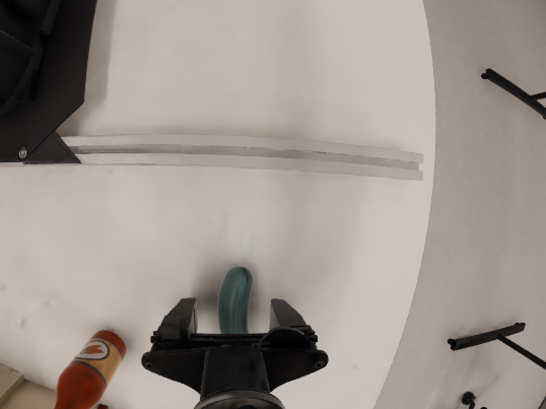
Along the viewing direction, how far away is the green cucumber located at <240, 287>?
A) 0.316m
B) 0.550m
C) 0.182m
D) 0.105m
C
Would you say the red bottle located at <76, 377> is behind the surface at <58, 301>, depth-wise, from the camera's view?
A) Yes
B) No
B
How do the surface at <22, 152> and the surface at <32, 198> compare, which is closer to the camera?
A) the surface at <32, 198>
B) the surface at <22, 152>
B
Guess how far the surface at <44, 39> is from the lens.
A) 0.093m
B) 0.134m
B
